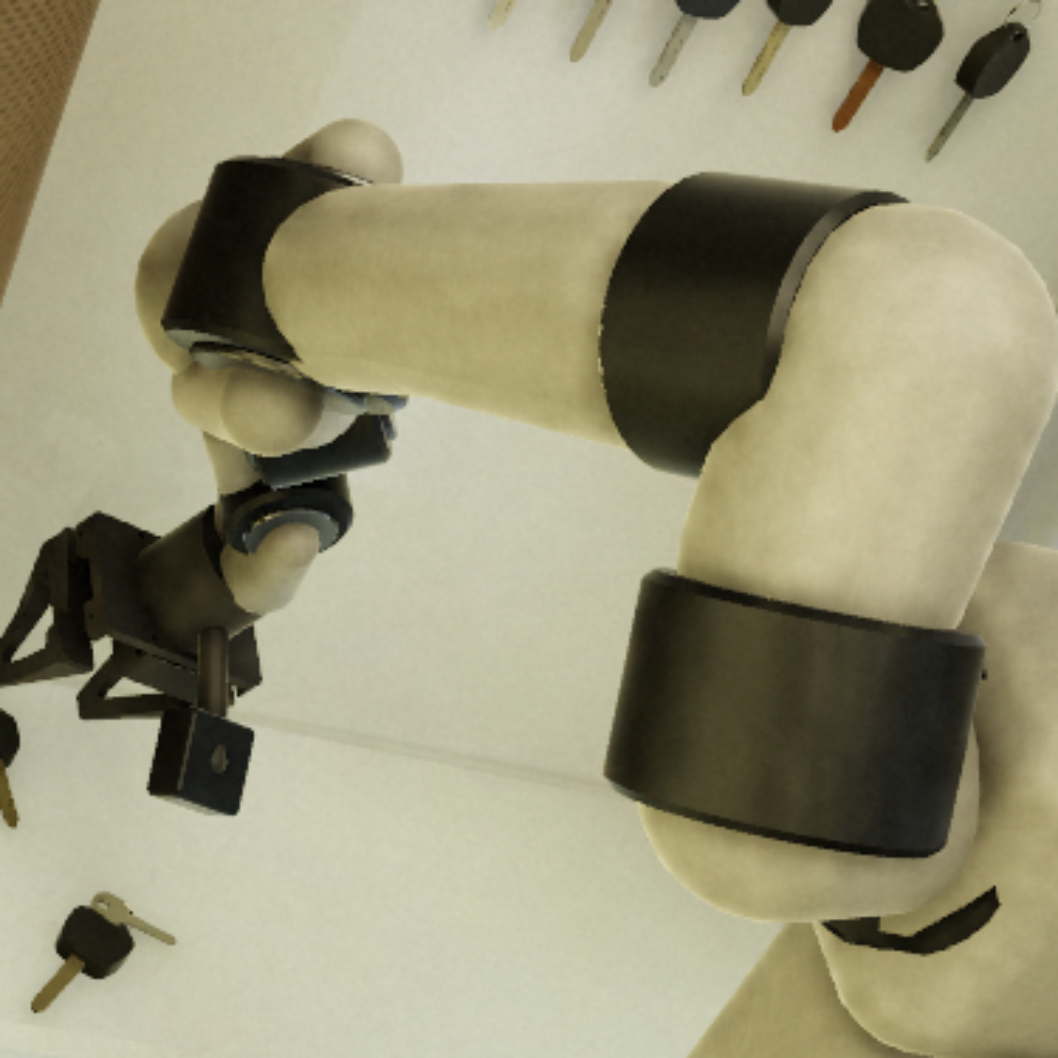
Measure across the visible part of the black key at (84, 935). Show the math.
Actual span ≈ 3.6 cm
Edges: (72, 911), (106, 978)
Span in the image = √((106 − 72)² + (978 − 911)²) = 75 px
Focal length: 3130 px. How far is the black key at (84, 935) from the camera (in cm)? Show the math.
Distance = focal length × actual span ÷ span in the image = 3130 × 3.6 ÷ 75 = 150.2 cm
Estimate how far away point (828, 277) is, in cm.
82.7
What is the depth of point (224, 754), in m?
1.414
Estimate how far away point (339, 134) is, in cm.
105.1
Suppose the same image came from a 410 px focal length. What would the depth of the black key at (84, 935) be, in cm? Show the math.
Distance = focal length × actual span ÷ span in the image = 410 × 3.6 ÷ 75 = 19.7 cm
